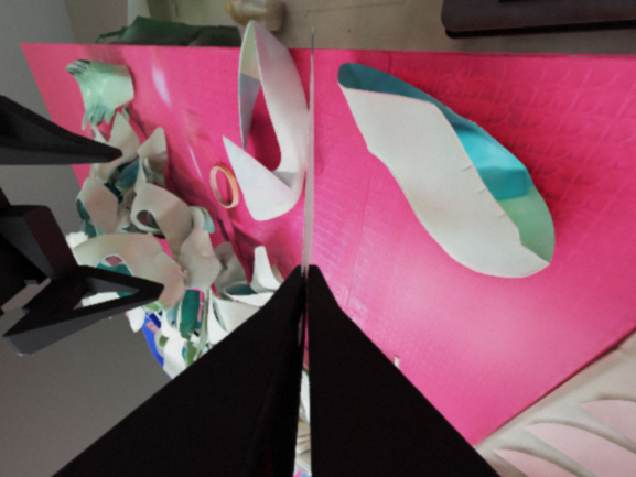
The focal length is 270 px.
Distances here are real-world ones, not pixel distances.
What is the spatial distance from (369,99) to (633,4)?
2.218 feet

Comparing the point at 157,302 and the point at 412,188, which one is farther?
the point at 157,302

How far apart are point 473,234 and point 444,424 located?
233 mm

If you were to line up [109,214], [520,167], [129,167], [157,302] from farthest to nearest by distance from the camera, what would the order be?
1. [129,167]
2. [109,214]
3. [157,302]
4. [520,167]

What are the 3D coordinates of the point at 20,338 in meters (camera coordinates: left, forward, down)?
(0.171, 0.157, 0.058)

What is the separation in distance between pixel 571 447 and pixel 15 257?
0.524 meters

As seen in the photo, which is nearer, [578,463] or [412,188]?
[412,188]

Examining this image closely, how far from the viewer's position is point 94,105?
0.701 metres

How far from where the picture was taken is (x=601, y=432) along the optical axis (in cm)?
26.1

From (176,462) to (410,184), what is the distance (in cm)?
25.4

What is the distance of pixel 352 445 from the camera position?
0.029 meters

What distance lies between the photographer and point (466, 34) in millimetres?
744

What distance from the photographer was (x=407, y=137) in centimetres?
22.6

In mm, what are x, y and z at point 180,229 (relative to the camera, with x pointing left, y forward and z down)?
(307, 614, -19)

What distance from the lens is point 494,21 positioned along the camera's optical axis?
641mm

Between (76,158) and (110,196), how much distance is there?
64.4cm

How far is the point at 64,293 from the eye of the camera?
0.183 metres

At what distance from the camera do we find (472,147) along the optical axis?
253 millimetres

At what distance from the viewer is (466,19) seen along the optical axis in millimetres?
666

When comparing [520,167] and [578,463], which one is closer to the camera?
[520,167]

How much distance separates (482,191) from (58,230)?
31.0 centimetres

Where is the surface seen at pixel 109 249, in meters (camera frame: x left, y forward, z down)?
(0.406, 0.535, 0.022)

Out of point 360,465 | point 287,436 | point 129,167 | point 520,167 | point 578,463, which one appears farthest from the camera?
point 129,167
